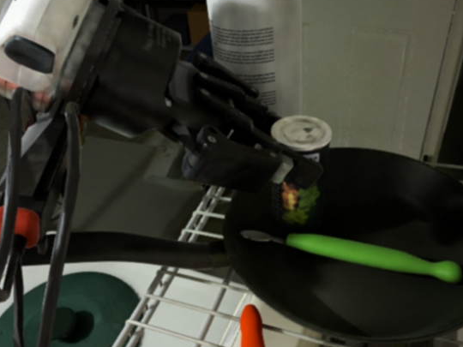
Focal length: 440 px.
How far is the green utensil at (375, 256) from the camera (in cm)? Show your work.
Physical span ≈ 15.6 cm
Opposite edges: (248, 230), (461, 274)
Apparent span = sqrt((461 - 248)^2 + (274 - 230)^2) = 217 px
Distance = focal length * physical span / apparent span = 440 * 15.6 / 217 = 31.6 cm
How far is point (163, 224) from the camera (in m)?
2.154
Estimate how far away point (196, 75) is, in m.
0.297
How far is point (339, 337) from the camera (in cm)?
25.8
